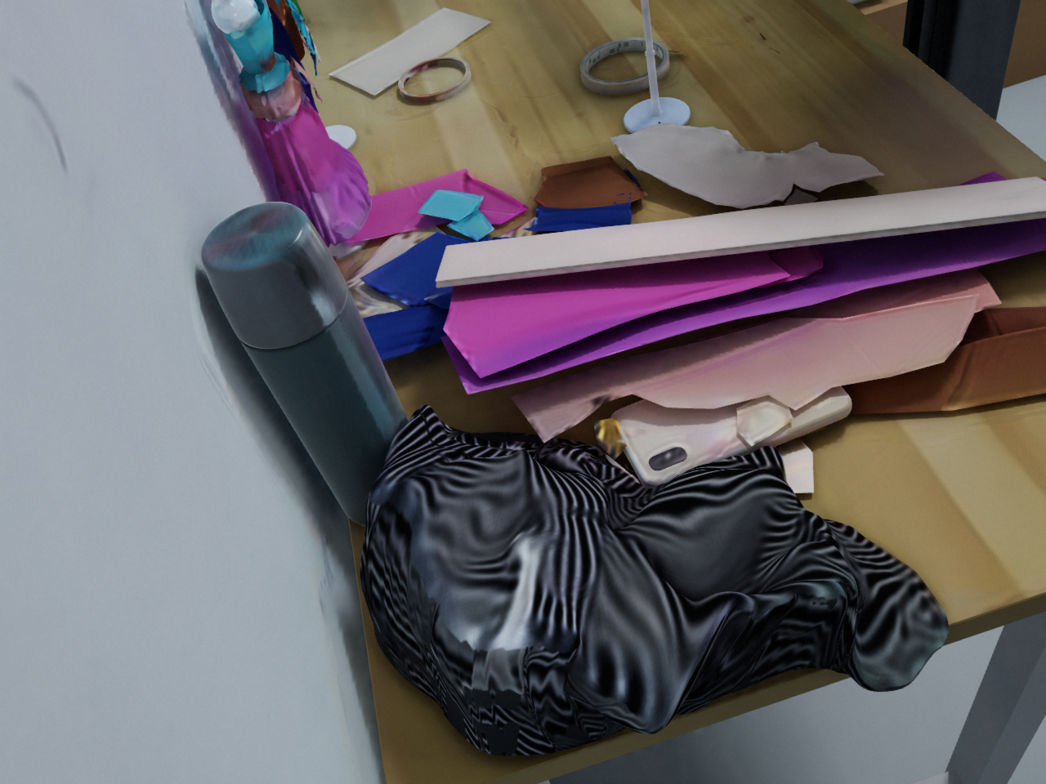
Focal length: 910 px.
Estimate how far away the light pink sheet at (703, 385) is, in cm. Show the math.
Actual size: about 32.8 cm
Edges: (537, 433), (1000, 300)
Apparent size = sqrt((1000 - 537)^2 + (433 - 300)^2) = 482 px
Depth = focal length * actual size / apparent size = 910 * 32.8 / 482 = 61.9 cm
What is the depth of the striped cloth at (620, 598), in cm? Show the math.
Actual size: about 32.0 cm
Edges: (360, 568), (947, 637)
Apparent size = sqrt((947 - 360)^2 + (637 - 568)^2) = 591 px
Depth = focal length * actual size / apparent size = 910 * 32.0 / 591 = 49.3 cm
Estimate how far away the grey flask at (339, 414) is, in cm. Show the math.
Actual size: about 6.5 cm
Edges: (297, 435), (393, 388)
Apparent size = sqrt((393 - 297)^2 + (435 - 388)^2) = 107 px
Depth = focal length * actual size / apparent size = 910 * 6.5 / 107 = 55.3 cm
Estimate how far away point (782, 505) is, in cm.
51.9
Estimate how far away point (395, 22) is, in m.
1.128
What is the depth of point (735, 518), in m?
0.516
